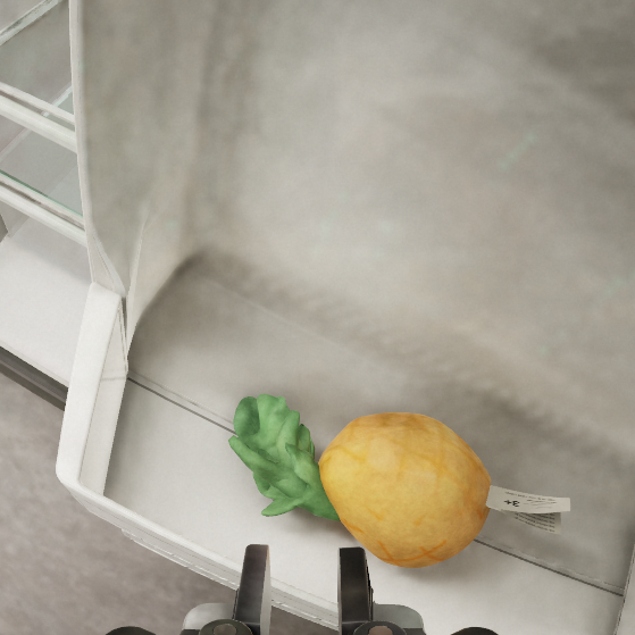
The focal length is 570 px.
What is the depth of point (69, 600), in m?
0.967
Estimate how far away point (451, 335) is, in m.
0.328
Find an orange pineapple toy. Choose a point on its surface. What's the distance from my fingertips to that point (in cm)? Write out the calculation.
Where the fingertips would meet: pixel (305, 574), depth ≈ 15.4 cm
Orange pineapple toy: pixel (383, 473), depth ≈ 26.3 cm
Forward = object depth - fingertip depth = 26.3 - 15.4 = 10.9 cm
Right of the fingertips ≈ 3.6 cm
Down from the fingertips ≈ -0.2 cm
Distance = sqrt(forward^2 + right^2 + down^2) = sqrt(10.9^2 + 3.6^2 + (-0.2)^2) = 11.5 cm
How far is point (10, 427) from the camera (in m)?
1.080
